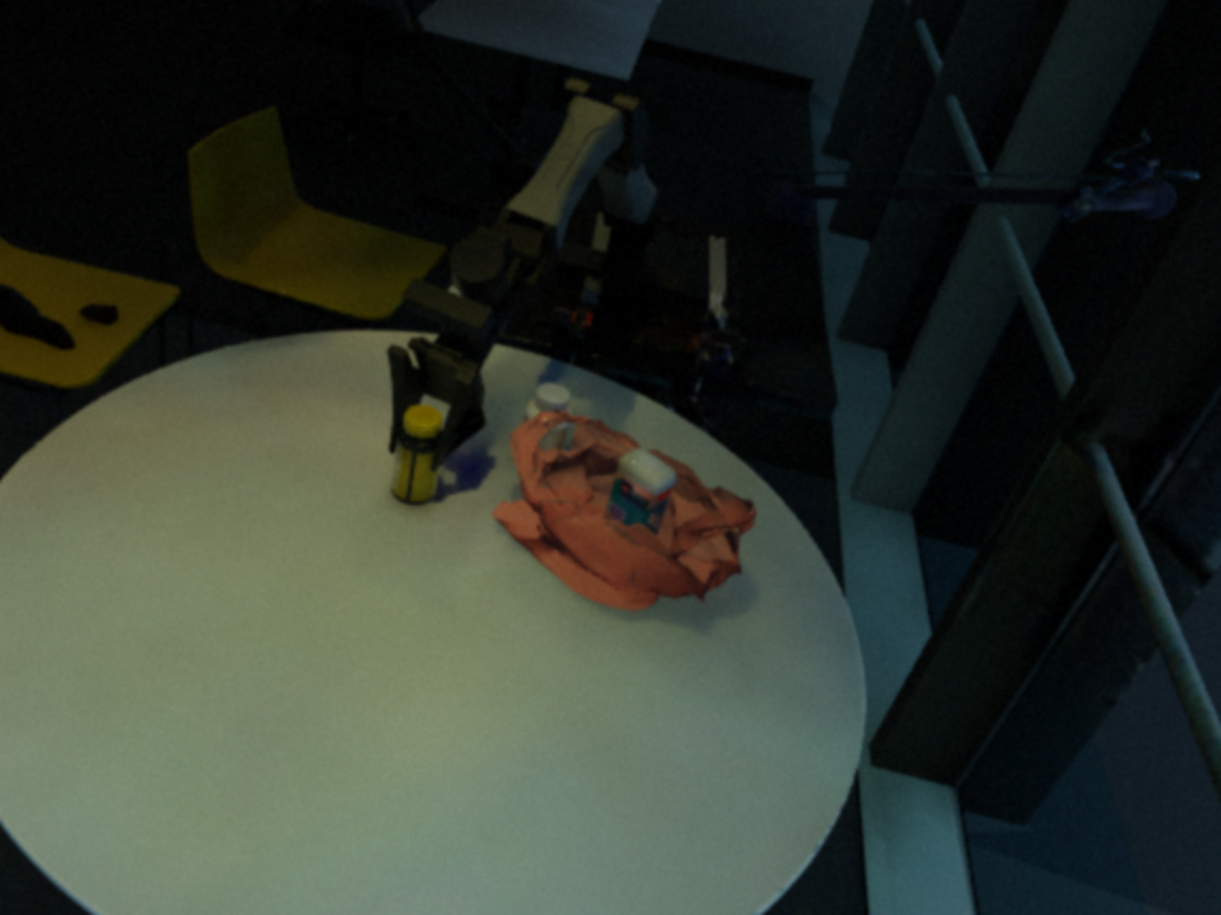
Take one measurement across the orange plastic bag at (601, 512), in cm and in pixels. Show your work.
Physical size ≈ 24.2 cm
Edge pixels: (518, 470), (728, 578)
Apparent size = sqrt((728 - 518)^2 + (578 - 470)^2) = 236 px
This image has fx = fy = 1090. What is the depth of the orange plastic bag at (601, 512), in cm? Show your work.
Distance = focal length * physical size / apparent size = 1090 * 24.2 / 236 = 111.8 cm
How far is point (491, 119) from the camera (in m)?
1.87
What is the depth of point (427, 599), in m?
1.09
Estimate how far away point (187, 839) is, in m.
0.84
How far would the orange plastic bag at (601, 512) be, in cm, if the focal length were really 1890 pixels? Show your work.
Distance = focal length * physical size / apparent size = 1890 * 24.2 / 236 = 193.8 cm
